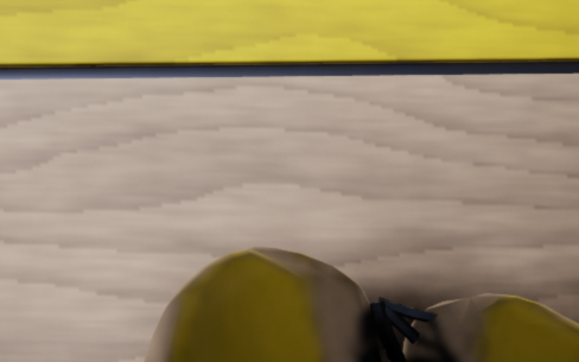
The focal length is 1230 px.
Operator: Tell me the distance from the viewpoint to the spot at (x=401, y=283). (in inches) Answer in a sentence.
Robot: Seen from the camera, the spot at (x=401, y=283) lies at a depth of 4.2 inches.
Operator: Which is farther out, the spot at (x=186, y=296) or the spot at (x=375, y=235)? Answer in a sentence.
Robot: From the camera's viewpoint, the farther of the spot at (x=186, y=296) and the spot at (x=375, y=235) is the spot at (x=375, y=235).
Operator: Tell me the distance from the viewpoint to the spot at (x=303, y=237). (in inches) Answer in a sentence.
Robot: By my estimate, the spot at (x=303, y=237) is 4.3 inches from the camera.
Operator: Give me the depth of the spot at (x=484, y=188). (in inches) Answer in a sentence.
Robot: In this image, the depth of the spot at (x=484, y=188) is roughly 4.3 inches.
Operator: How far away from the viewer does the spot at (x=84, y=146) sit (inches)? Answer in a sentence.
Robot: The spot at (x=84, y=146) lies at roughly 4.3 inches from the camera.
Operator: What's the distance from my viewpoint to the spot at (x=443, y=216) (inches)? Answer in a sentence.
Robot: The range from the camera to the spot at (x=443, y=216) is 4.3 inches.
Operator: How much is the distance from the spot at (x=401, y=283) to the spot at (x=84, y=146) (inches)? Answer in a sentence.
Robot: The real-world distance between the spot at (x=401, y=283) and the spot at (x=84, y=146) is approximately 1.2 inches.
